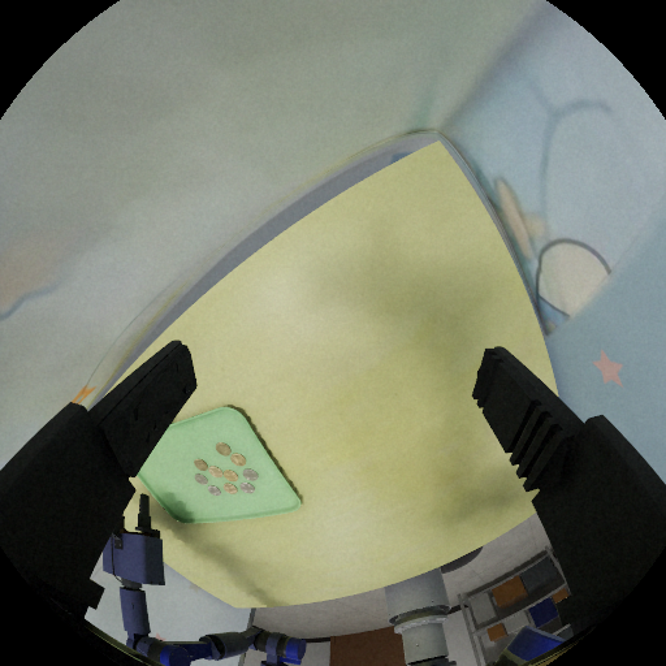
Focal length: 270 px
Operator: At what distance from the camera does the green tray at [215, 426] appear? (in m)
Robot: 0.333 meters.
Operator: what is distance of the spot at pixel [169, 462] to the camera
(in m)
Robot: 0.355 meters.
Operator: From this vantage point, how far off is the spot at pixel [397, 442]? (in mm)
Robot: 335 millimeters.
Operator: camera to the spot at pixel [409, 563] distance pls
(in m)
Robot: 0.410 meters.
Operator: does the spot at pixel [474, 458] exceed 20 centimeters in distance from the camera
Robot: Yes.
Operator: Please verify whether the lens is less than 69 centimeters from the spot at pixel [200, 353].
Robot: Yes.
